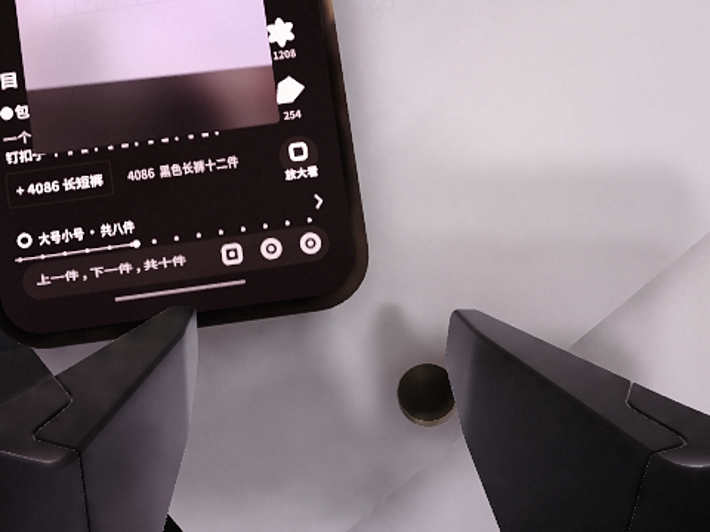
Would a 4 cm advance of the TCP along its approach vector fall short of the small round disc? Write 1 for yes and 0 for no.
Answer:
0
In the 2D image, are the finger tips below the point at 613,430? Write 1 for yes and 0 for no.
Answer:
0
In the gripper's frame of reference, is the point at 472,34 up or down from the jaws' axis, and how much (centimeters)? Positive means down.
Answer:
-4.6
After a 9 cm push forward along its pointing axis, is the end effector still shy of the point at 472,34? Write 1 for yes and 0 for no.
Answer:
0
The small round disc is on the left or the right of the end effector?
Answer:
right
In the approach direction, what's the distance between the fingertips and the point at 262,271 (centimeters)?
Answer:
3.0
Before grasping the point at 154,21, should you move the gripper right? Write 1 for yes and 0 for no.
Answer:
0
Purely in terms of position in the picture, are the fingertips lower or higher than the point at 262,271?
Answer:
lower
